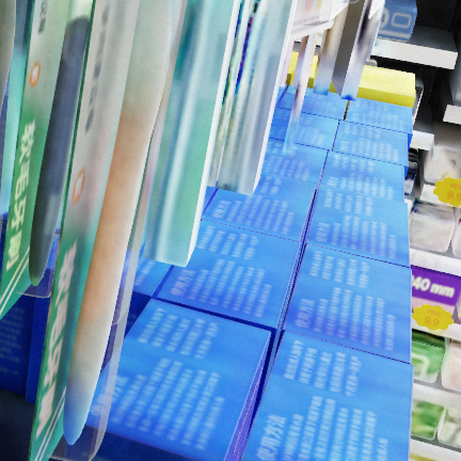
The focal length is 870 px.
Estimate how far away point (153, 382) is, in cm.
41.6
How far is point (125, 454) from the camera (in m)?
0.378
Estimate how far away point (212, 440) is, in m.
0.381
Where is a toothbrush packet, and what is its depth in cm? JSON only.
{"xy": [88, 361], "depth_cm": 23.5}
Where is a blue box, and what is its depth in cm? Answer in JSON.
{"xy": [352, 142], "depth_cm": 83.4}
